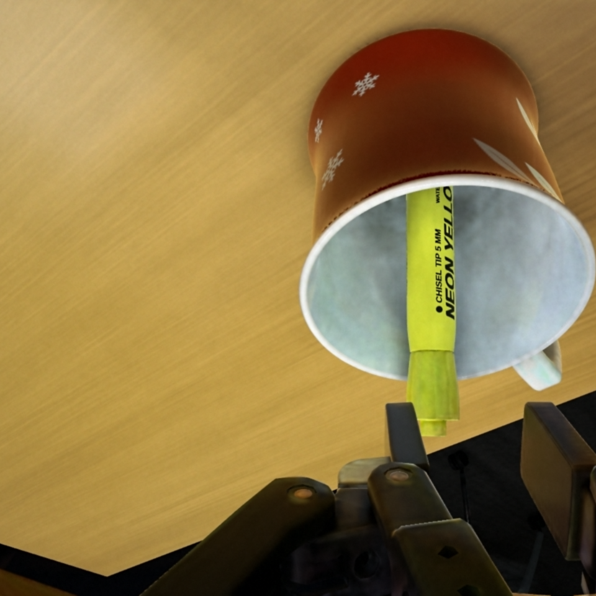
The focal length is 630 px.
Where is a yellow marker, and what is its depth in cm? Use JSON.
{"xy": [435, 288], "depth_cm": 21.8}
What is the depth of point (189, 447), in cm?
44.8
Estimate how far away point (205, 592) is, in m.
0.09
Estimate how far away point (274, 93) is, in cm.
24.5
